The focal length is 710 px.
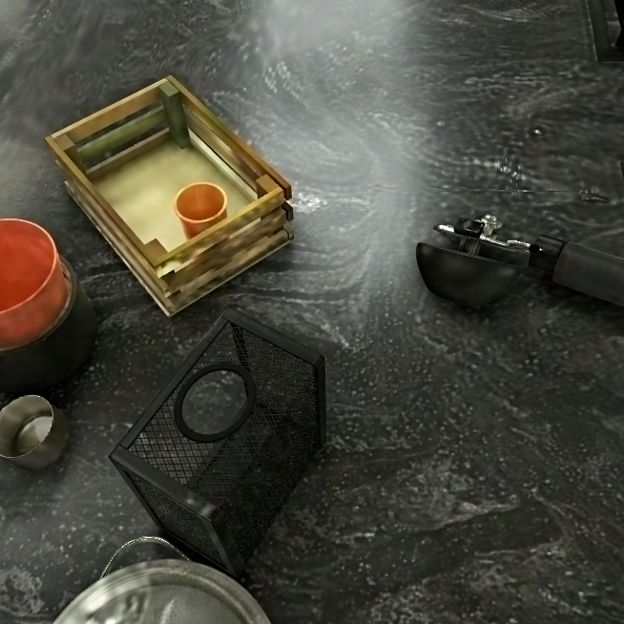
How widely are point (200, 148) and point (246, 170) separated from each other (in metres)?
0.071

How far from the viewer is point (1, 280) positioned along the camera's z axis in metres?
0.490

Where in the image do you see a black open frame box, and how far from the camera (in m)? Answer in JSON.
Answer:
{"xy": [231, 561], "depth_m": 0.378}

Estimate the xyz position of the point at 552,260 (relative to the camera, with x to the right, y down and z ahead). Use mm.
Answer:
(156, -34, 461)

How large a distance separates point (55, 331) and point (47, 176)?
198 millimetres

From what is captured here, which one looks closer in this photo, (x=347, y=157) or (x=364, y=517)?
(x=364, y=517)

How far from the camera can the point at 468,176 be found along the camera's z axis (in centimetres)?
57.9

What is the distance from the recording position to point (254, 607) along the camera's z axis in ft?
1.142

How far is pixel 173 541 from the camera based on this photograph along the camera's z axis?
424 mm

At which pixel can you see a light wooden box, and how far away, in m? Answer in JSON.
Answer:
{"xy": [128, 205], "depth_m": 0.566}

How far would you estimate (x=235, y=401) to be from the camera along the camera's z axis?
47.3 cm

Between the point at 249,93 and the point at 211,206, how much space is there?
0.168 m

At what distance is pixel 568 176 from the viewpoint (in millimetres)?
576

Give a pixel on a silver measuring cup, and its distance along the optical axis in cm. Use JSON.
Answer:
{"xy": [39, 428], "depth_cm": 46.1}

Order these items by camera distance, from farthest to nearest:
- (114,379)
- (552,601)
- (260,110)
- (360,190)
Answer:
(260,110)
(360,190)
(114,379)
(552,601)

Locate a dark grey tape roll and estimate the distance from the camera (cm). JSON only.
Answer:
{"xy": [52, 350], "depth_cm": 45.8}

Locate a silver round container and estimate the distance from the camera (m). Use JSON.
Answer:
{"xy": [111, 565], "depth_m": 0.375}

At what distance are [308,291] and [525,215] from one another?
18.2cm

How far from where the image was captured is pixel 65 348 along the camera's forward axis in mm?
466

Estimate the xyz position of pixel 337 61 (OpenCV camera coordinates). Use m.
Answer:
(0.023, -0.232, 0.663)

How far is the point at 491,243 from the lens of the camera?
19.64 inches
